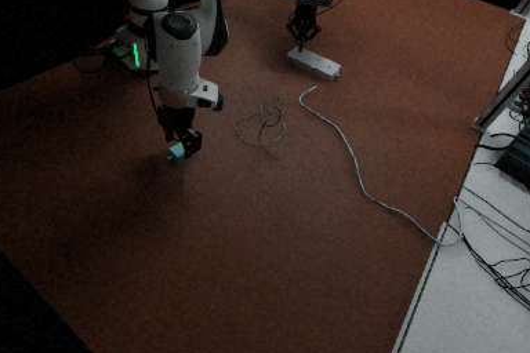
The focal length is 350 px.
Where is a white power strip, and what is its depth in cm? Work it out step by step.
Pixel: (313, 65)
Edges: (289, 51), (339, 75)
Apparent size = √((339 - 289)² + (75 - 51)²) = 55 px
Actual size ≈ 20.2 cm
Distance from the camera = focal length × actual size / apparent size = 350 × 20.2 / 55 = 128.5 cm
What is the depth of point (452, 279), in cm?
78.6
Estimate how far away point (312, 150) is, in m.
1.00
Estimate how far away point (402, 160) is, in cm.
101.5
